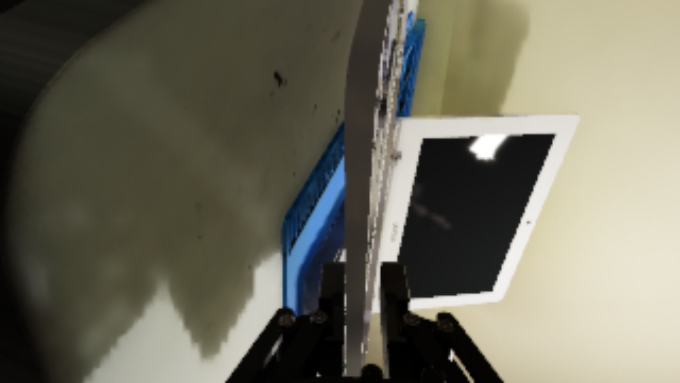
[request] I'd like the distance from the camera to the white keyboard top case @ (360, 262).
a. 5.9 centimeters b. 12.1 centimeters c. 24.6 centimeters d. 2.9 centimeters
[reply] b
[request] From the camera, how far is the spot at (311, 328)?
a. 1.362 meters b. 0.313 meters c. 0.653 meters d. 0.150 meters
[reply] d
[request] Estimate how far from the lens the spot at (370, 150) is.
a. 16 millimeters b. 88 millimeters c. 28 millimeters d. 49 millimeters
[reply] b
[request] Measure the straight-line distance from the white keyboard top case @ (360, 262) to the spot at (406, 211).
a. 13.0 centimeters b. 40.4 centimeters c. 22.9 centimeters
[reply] b
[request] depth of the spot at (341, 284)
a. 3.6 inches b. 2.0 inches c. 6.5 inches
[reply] c
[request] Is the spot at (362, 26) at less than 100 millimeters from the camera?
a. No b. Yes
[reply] b
